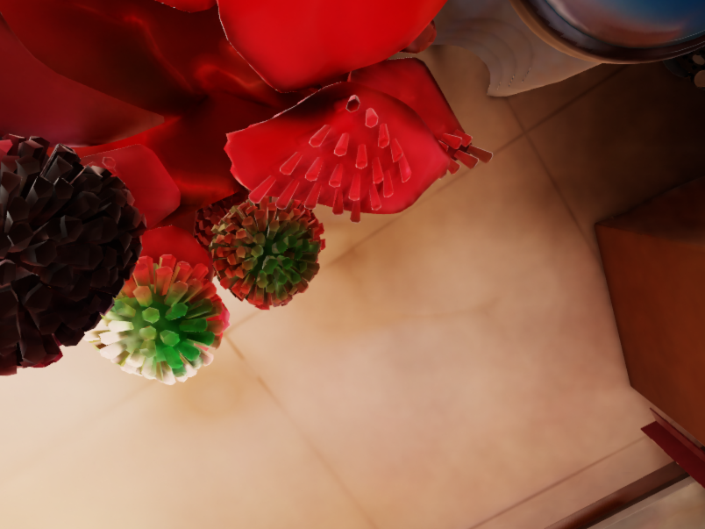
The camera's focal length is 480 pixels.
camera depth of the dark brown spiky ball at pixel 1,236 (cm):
19.5
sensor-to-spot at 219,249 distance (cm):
36.4
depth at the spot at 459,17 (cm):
57.0
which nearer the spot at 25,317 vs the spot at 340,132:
spot at 25,317
